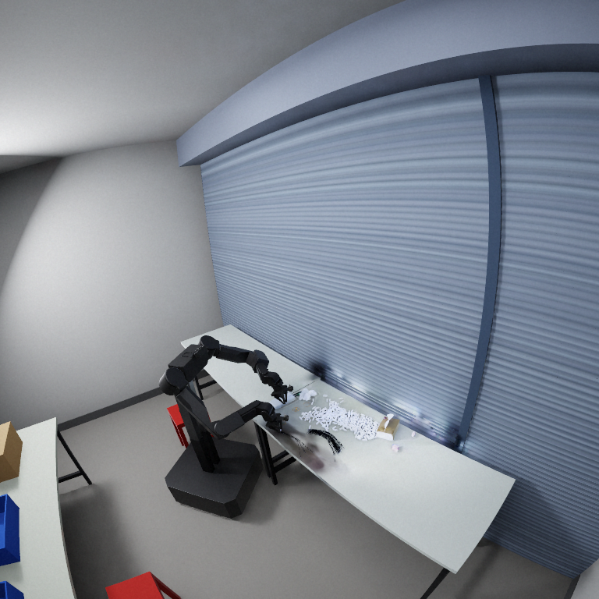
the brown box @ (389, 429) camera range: 1.6 meters
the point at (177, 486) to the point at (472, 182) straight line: 2.6 meters
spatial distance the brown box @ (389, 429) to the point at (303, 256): 1.3 meters
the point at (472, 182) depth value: 1.1 meters
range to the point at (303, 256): 2.1 meters
